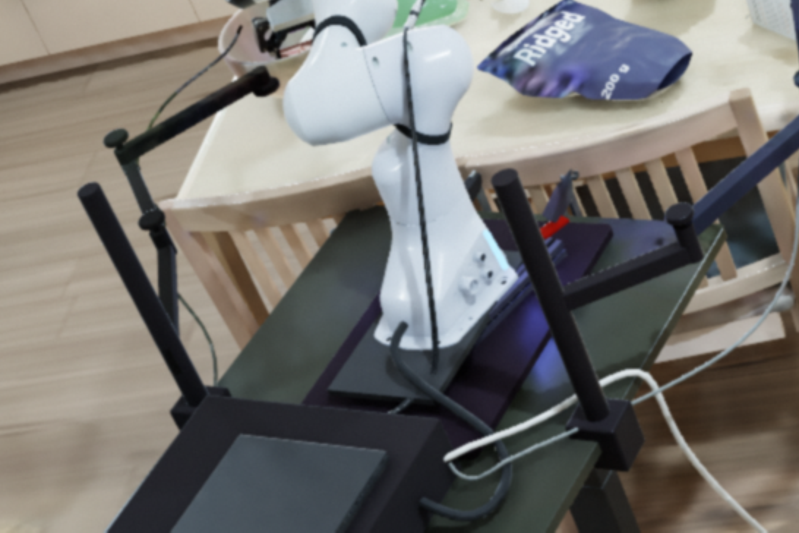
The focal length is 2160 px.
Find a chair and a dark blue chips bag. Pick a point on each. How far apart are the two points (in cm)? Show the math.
Chair: at (226, 214), depth ≈ 334.5 cm
Dark blue chips bag: at (578, 65), depth ≈ 335.1 cm
Gap in the image plane ≈ 59.5 cm
Depth gap = 335.1 - 334.5 = 0.6 cm
Distance = √(gap in the image plane² + depth gap²) = √(59.5² + 0.6²) = 59.5 cm
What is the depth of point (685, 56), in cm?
333.9
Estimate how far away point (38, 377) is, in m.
4.722
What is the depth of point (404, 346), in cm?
290.6
